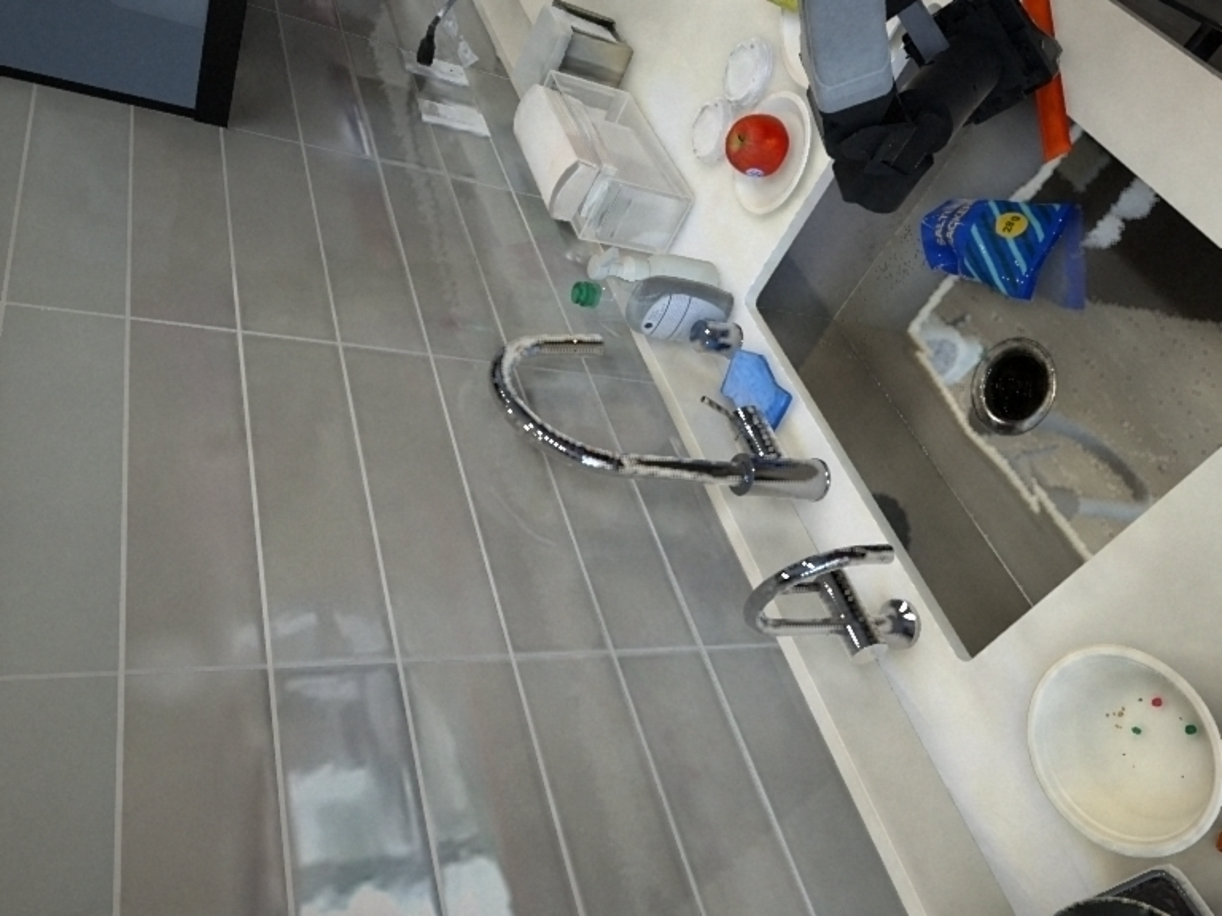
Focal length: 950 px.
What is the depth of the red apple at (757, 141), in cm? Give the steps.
Actual size ≈ 7.6 cm
Opposite edges: (757, 113), (757, 177)
Apparent size = 177 - 113 = 64 px
Depth = focal length · actual size / apparent size = 950 · 7.6 / 64 = 112.8 cm
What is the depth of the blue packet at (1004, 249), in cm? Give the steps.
Actual size ≈ 15.1 cm
Opposite edges: (923, 244), (1049, 252)
Apparent size = √((1049 - 923)² + (252 - 244)²) = 126 px
Depth = focal length · actual size / apparent size = 950 · 15.1 / 126 = 113.8 cm
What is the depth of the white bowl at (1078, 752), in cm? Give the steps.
Actual size ≈ 15.4 cm
Opposite edges: (1124, 646), (1124, 853)
Apparent size = 853 - 646 = 207 px
Depth = focal length · actual size / apparent size = 950 · 15.4 / 207 = 70.7 cm
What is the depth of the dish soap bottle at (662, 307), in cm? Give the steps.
Actual size ≈ 8.1 cm
Opposite edges: (658, 336), (668, 276)
Apparent size = √((668 - 658)² + (336 - 276)²) = 61 px
Depth = focal length · actual size / apparent size = 950 · 8.1 / 61 = 126.1 cm
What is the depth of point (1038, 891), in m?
0.83
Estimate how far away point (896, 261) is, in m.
1.25
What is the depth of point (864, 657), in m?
0.93
